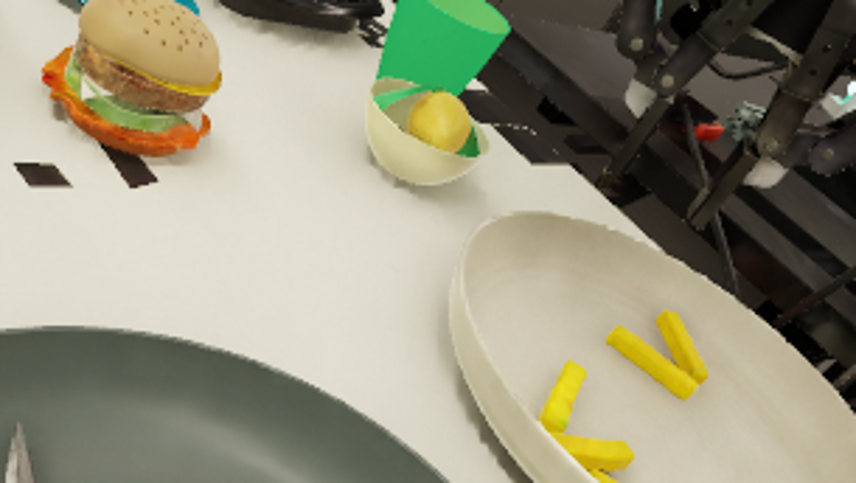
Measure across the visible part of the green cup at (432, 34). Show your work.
Actual span ≈ 6.9 cm
Opposite edges: (390, 21), (490, 54)
Span in the image = sqrt((490 - 390)^2 + (54 - 21)^2) = 105 px
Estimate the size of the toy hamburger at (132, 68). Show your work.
Actual span ≈ 8.1 cm
Opposite edges: (78, 31), (210, 121)
Span in the image = sqrt((210 - 78)^2 + (121 - 31)^2) = 160 px
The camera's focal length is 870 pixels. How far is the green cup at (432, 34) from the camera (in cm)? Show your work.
Depth = focal length * actual span / span in the image = 870 * 6.9 / 105 = 57.2 cm
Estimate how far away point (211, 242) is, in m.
0.402
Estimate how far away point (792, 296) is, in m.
0.602
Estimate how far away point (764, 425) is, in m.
0.488
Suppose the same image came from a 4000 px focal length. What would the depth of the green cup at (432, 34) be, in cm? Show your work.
Depth = focal length * actual span / span in the image = 4000 * 6.9 / 105 = 262.9 cm
